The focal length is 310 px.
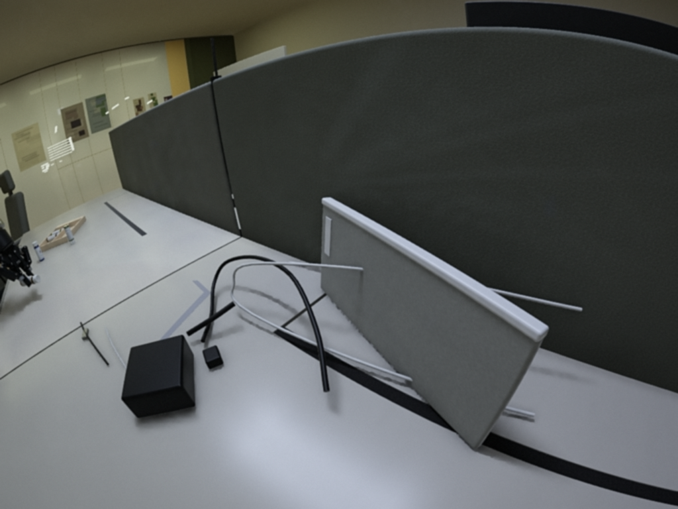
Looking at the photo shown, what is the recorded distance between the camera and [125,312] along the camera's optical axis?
50.8cm

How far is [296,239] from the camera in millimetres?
618

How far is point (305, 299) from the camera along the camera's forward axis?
0.40m

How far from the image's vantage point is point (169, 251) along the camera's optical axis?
728 mm

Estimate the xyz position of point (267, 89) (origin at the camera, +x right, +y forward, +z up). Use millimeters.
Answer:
(-127, 485, 291)

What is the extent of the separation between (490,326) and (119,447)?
43.5 cm

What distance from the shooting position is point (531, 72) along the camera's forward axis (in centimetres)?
23.6

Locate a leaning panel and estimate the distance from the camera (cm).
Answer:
(414,316), 31.7 cm

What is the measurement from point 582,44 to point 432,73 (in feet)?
0.58

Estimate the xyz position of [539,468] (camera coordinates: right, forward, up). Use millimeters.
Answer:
(203, 215, -217)

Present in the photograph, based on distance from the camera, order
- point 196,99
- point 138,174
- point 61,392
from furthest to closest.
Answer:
point 138,174, point 196,99, point 61,392

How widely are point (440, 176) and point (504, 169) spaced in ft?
0.27

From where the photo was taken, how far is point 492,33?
0.24m

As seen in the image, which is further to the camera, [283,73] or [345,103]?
[283,73]

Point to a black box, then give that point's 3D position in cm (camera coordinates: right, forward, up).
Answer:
(154,362), at (-24.0, 33.7, -14.1)

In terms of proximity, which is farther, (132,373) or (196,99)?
(196,99)

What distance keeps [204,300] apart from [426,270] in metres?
0.41

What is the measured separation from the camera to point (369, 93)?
1.221 feet

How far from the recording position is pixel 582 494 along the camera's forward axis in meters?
0.17
